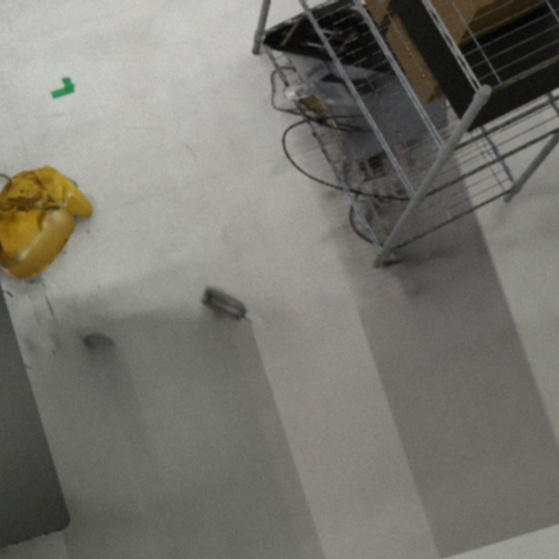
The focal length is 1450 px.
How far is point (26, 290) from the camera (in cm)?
436.6
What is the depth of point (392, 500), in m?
4.257
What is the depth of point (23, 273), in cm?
435.8
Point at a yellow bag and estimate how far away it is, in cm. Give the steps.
Location: (42, 227)
Opposite edges: (23, 170), (52, 261)
Span in pixels = sqrt((52 - 23)^2 + (261 - 170)^2) = 96 px
Real span ≈ 28.5 cm
Depth = focal length * real span / span in pixels = 1450 * 28.5 / 96 = 430.5 cm
